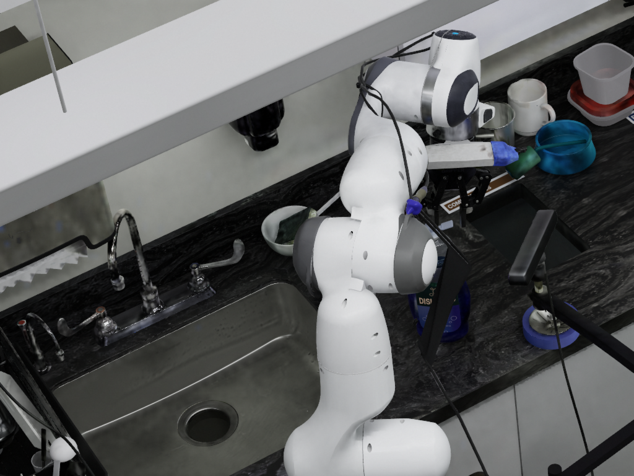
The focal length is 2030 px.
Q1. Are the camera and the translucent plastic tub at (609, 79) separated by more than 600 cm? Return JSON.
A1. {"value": false}

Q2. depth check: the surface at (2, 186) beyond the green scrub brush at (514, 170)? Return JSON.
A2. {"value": false}

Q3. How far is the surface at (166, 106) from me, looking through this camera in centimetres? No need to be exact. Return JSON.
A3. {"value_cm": 199}

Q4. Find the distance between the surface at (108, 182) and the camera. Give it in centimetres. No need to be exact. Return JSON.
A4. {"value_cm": 375}

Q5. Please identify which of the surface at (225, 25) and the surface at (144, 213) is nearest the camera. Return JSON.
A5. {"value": "surface at (225, 25)"}

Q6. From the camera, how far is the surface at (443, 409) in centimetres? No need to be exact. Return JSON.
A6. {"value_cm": 362}

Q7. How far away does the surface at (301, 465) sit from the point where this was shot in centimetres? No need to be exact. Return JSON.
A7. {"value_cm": 309}

